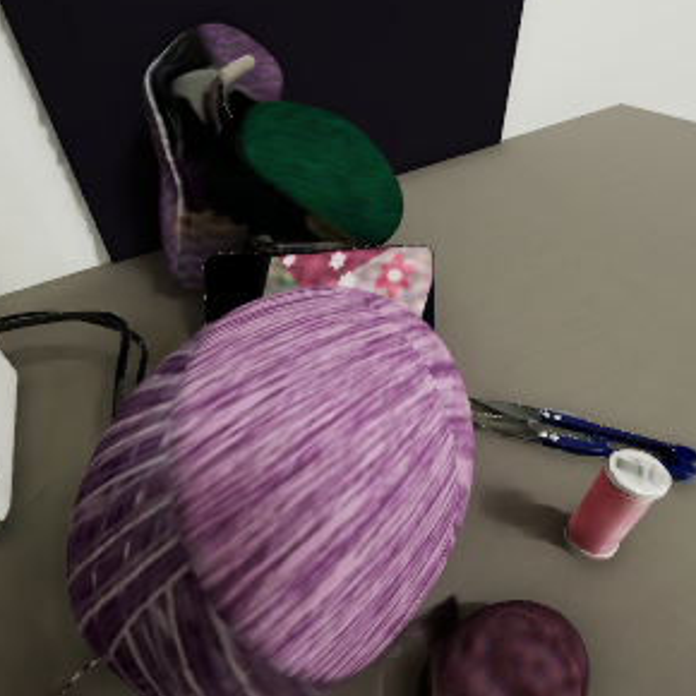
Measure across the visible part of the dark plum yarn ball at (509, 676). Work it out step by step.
Physical size: about 5.7 cm
Opposite edges: (420, 676), (589, 676)
Apparent size = 589 - 420 = 169 px
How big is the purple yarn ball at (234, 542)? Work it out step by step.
Physical size: about 15.1 cm
Opposite edges: (110, 667), (438, 338)
Apparent size = sqrt((438 - 110)^2 + (667 - 338)^2) = 465 px
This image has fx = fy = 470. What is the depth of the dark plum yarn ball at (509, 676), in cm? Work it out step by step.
Distance = focal length * physical size / apparent size = 470 * 5.7 / 169 = 15.9 cm
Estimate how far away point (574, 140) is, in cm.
53.7
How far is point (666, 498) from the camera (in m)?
0.229
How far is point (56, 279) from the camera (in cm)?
44.1
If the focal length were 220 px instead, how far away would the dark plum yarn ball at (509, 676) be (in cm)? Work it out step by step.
Distance = focal length * physical size / apparent size = 220 * 5.7 / 169 = 7.4 cm
